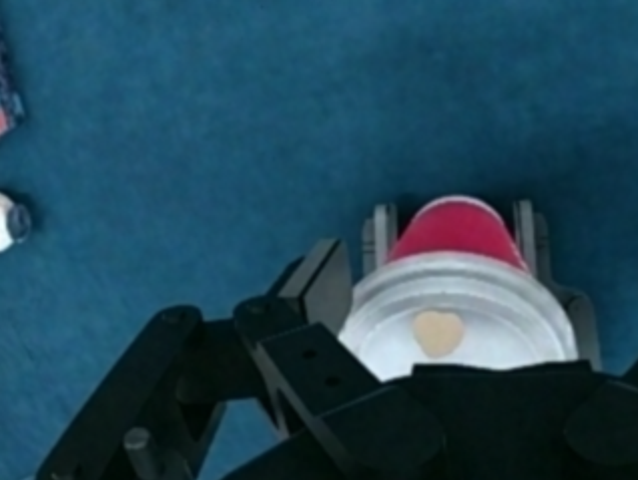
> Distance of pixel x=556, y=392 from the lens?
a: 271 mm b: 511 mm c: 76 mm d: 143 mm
c
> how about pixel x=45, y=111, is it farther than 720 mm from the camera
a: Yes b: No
b
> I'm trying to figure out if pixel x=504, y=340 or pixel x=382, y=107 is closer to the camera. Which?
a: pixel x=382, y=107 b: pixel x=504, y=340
b
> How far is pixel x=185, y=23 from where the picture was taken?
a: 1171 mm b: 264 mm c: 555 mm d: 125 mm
b
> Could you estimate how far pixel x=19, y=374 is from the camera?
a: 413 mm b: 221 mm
a
